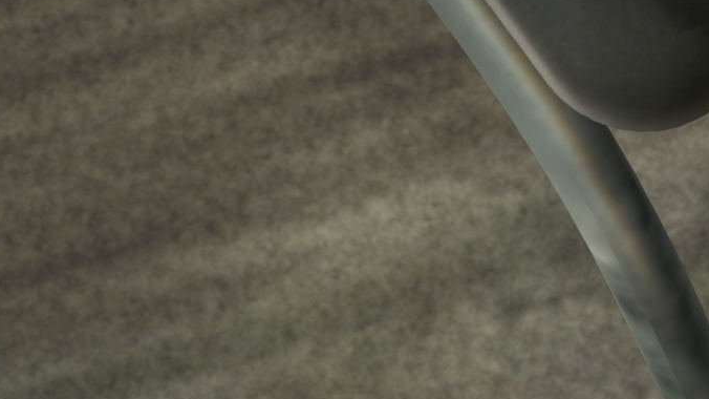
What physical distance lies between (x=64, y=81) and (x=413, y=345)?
0.152m

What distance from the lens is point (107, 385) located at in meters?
1.443

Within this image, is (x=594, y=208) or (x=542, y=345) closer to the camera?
(x=594, y=208)

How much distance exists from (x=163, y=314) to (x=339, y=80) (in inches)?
3.98

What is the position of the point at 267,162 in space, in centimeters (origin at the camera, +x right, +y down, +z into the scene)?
(-2.9, -1.3, 146.3)

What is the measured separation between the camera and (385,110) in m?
1.467

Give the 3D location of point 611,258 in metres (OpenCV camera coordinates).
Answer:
(0.075, 0.017, 1.255)

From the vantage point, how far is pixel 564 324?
144.1cm

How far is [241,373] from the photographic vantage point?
4.730 feet

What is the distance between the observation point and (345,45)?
1475 mm

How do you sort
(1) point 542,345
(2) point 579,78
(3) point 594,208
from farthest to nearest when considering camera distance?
(1) point 542,345 > (3) point 594,208 > (2) point 579,78

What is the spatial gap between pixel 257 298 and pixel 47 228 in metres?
0.076

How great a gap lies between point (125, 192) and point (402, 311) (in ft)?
0.338

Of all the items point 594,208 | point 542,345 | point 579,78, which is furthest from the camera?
point 542,345

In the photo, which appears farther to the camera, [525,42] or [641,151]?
[641,151]

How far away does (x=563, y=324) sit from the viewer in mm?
1441

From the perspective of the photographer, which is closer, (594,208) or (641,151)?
(594,208)

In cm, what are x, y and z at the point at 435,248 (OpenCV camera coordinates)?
(2.7, 1.6, 145.1)

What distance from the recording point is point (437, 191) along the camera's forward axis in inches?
57.37

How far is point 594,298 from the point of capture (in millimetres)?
1443

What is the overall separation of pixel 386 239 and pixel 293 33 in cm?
8.1

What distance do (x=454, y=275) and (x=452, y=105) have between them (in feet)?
0.198

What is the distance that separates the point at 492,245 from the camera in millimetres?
1451
